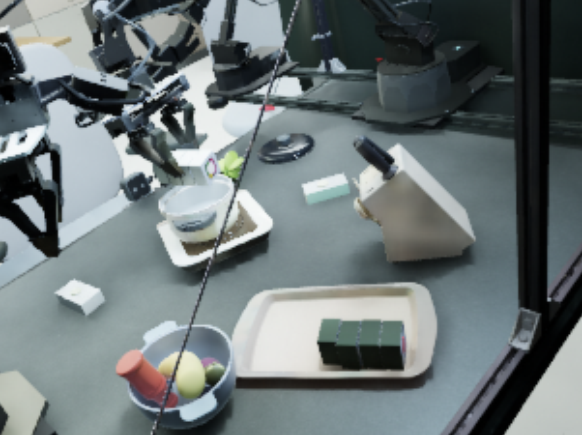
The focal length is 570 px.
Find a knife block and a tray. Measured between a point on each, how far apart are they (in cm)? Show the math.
Knife block: pixel (426, 227), depth ≈ 69.5 cm
Tray: pixel (279, 343), depth ≈ 66.6 cm
Gap in the image plane ≈ 22.5 cm
Depth gap = 69.5 − 66.6 = 2.9 cm
Distance = √(gap in the image plane² + depth gap²) = √(22.5² + 2.9²) = 22.7 cm
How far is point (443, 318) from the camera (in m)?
0.637
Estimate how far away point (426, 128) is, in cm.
101.2
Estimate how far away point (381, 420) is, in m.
0.546
